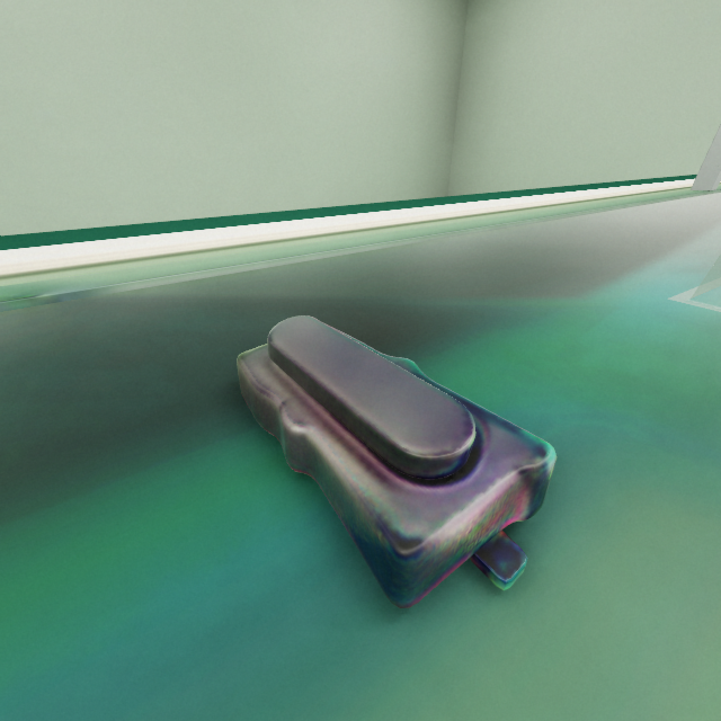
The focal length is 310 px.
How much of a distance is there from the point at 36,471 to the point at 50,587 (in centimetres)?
4.5

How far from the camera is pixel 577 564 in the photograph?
7.0 centimetres

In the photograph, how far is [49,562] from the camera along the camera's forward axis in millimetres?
74

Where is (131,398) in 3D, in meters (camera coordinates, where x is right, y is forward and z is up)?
(-0.093, 0.127, -0.015)

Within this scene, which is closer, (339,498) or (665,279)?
(339,498)

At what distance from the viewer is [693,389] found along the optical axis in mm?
123

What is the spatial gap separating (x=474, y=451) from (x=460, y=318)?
12.5cm

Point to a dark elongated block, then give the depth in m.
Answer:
(444, 472), 0.065 m

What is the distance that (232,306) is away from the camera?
0.690 feet

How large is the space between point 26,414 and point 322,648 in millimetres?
140

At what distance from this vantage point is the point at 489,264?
28.4cm

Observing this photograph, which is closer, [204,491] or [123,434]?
[204,491]

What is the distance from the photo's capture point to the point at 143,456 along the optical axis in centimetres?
10.1

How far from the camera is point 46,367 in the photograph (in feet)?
0.490

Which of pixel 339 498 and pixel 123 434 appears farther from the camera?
pixel 123 434

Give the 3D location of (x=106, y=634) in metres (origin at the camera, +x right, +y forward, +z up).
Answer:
(-0.050, 0.062, -0.054)

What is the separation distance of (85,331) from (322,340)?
169 millimetres

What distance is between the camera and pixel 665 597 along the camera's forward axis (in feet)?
0.212
